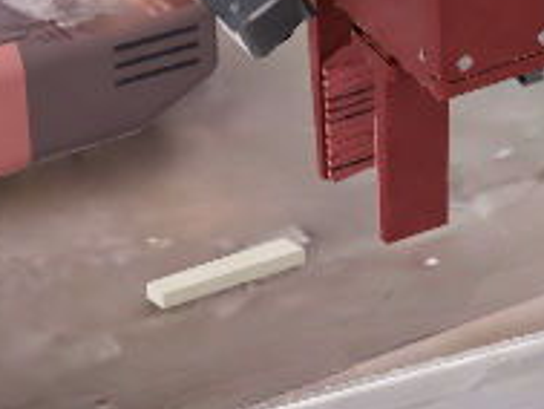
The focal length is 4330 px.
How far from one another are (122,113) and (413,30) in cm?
23.7

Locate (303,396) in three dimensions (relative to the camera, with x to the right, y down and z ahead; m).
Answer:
(0.010, 0.060, 1.364)

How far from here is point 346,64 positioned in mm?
1350

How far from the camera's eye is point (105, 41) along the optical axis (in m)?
1.45

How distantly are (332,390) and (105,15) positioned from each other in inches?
6.60

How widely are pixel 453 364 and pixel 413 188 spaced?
0.185ft

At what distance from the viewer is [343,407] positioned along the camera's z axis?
1.33 m

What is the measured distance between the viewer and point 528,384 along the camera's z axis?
1348 mm

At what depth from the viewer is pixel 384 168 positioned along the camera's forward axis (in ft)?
4.35

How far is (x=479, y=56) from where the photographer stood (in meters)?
1.24

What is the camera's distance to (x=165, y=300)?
1411mm

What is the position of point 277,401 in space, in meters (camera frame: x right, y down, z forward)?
(0.002, 0.062, 1.367)

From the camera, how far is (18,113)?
1445 mm

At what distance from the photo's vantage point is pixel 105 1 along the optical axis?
4.758ft

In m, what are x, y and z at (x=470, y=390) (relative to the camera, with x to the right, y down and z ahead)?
(0.062, 0.058, 1.344)
